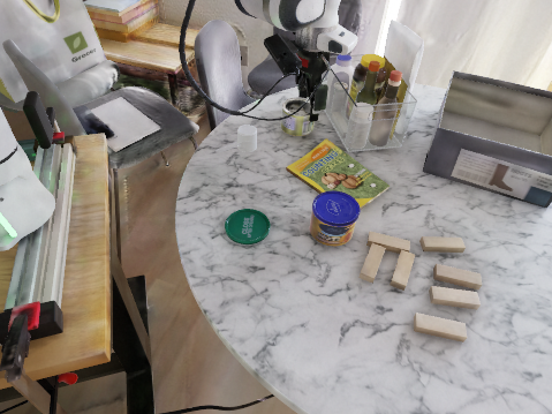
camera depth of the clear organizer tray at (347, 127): 91.5 centimetres
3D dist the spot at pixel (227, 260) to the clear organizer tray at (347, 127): 43.7 centimetres
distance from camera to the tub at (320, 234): 71.4 centimetres
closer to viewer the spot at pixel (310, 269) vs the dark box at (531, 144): The spot at pixel (310, 269)
